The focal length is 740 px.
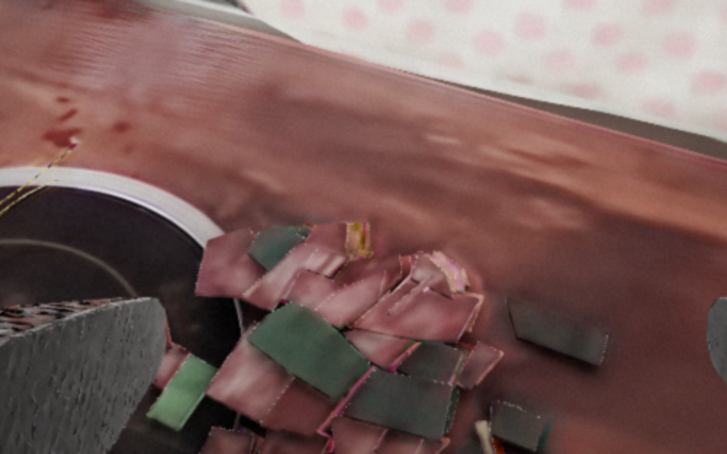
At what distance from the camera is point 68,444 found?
0.317ft

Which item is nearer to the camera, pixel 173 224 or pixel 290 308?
pixel 290 308

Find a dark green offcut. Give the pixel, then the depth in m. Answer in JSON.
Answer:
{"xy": [407, 405], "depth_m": 0.354}

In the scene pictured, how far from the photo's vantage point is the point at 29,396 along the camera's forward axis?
0.087 metres

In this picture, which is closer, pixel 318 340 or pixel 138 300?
pixel 138 300

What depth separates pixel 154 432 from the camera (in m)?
0.367

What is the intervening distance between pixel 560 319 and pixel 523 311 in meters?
0.021

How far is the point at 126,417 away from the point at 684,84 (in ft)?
1.911

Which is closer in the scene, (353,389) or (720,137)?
(353,389)

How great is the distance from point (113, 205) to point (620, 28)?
0.402 m

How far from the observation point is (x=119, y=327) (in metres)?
0.111

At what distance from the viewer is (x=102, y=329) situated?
0.105 metres

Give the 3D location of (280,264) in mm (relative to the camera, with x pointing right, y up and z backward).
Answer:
(-45, -20, -404)

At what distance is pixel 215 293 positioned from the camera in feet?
1.289

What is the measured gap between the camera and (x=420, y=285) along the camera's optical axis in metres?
0.395

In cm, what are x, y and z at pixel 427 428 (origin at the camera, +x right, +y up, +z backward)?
(3.0, -9.5, -34.8)

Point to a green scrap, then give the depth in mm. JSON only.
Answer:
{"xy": [185, 393], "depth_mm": 377}

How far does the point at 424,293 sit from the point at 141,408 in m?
0.155

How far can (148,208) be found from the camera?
468 millimetres
